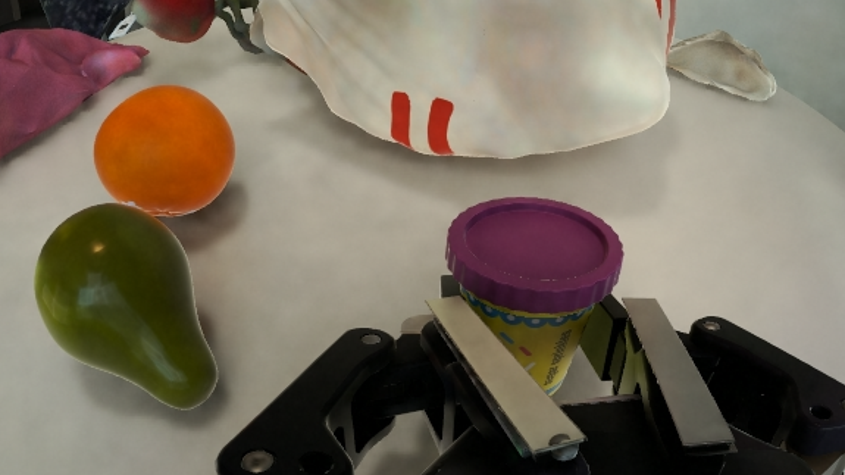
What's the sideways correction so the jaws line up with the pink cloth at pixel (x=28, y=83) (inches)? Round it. 14 in left.
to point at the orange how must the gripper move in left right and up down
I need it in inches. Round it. 6 in left, 2 in up.
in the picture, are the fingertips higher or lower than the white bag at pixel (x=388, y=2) Lower.
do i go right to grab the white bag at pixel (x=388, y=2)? No.
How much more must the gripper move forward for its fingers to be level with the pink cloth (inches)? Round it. 6 in.
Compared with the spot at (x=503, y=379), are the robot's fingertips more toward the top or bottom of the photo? Top.
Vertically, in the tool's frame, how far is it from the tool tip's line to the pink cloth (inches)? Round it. 4 in up.
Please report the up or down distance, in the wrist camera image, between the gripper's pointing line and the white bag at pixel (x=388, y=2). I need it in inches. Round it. 5 in up.
